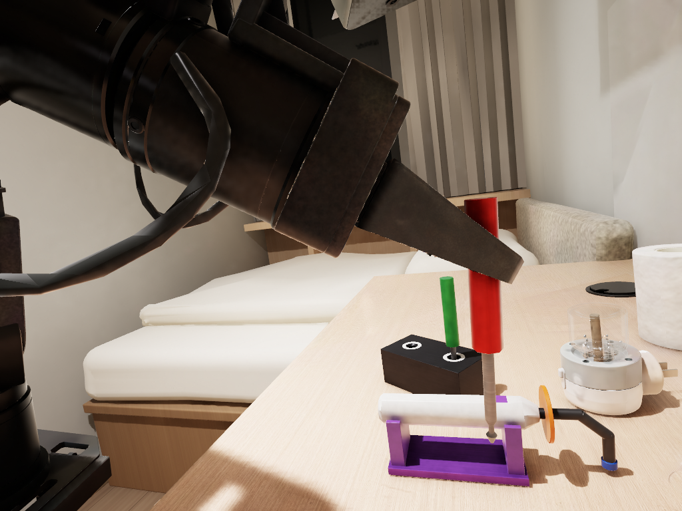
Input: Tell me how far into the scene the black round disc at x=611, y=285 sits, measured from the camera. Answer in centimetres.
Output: The black round disc at x=611, y=285 lies at roughly 62.2 centimetres from the camera.
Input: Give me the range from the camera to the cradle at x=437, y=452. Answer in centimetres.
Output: The distance between the camera and the cradle at x=437, y=452 comes out to 28.6 centimetres.
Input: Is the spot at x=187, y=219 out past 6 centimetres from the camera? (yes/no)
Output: yes
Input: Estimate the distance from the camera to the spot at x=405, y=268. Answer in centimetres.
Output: The spot at x=405, y=268 has a depth from the camera of 174.9 centimetres.
